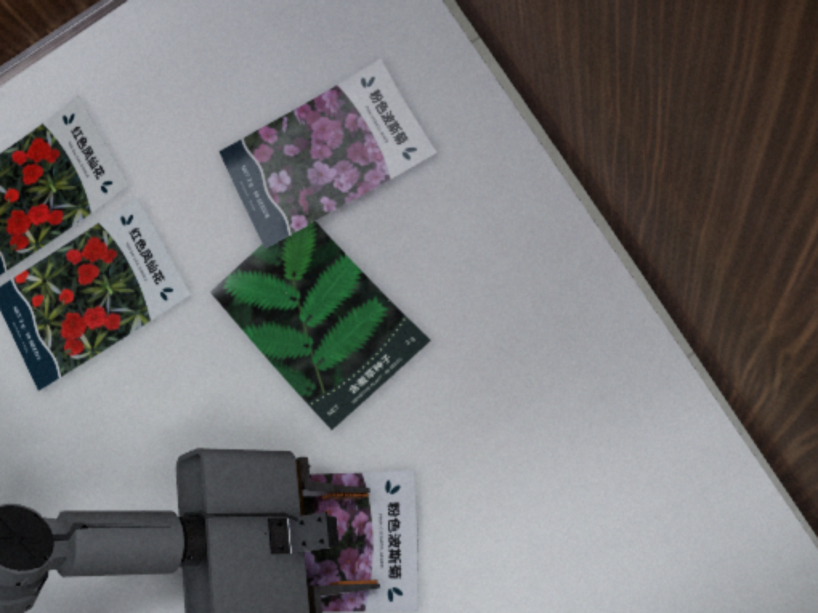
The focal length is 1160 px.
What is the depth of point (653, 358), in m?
0.928
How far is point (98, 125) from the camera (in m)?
1.127
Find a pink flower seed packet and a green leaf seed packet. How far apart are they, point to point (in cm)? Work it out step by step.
Pink flower seed packet: at (340, 150), depth ≈ 103.9 cm
Green leaf seed packet: at (331, 318), depth ≈ 101.1 cm
Difference in the image plane ≈ 15.3 cm
Depth difference = 103.9 - 101.1 = 2.8 cm
Distance = √(difference in the image plane² + depth difference²) = √(15.3² + 2.8²) = 15.6 cm
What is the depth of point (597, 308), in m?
0.949
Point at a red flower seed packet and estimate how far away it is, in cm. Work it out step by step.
Position in the image: (122, 267)
Edge pixels: (16, 342), (164, 245)
Size in pixels = √((164 - 16)² + (342 - 245)²) = 177 px
Actual size ≈ 16.9 cm
Depth = focal length × actual size / size in pixels = 1160 × 16.9 / 177 = 110.8 cm
